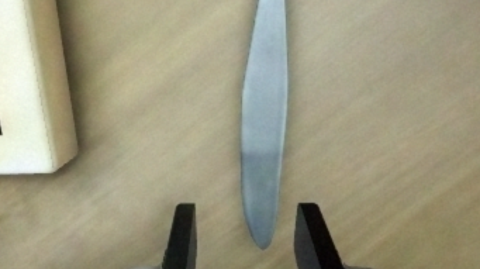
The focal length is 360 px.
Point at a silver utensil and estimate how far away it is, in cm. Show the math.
Pixel: (258, 128)
Endpoints: (241, 102), (288, 102)
Size in pixels = 288 - 241 = 47 px
Physical size ≈ 2.0 cm
Depth = focal length × physical size / size in pixels = 360 × 2.0 / 47 = 15.3 cm
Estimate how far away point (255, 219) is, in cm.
17.1
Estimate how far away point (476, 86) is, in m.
0.153
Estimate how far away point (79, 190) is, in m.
0.169
